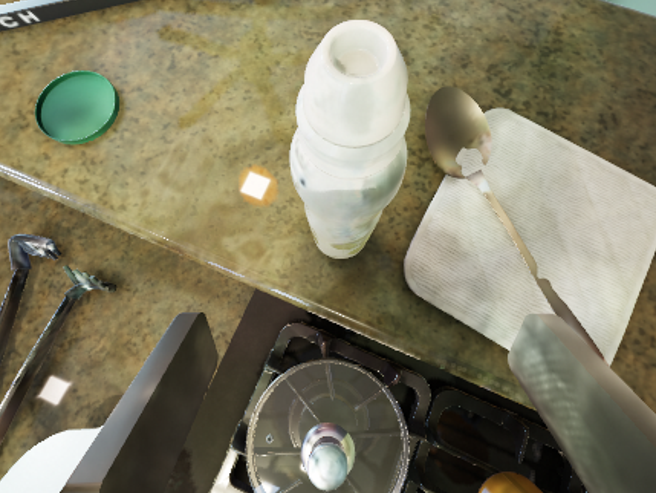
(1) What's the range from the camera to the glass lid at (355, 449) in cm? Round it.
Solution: It's 31 cm away.
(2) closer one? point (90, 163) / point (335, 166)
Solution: The nearer one is point (335, 166).
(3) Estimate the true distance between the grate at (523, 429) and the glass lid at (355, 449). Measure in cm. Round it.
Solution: Approximately 21 cm.
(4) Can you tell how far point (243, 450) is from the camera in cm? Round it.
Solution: 33 cm or so.
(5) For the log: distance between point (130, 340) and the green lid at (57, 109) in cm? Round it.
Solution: It comes to 31 cm.
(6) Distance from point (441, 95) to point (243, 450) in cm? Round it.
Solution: Around 45 cm, point to point.
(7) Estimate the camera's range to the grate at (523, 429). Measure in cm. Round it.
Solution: 34 cm or so.
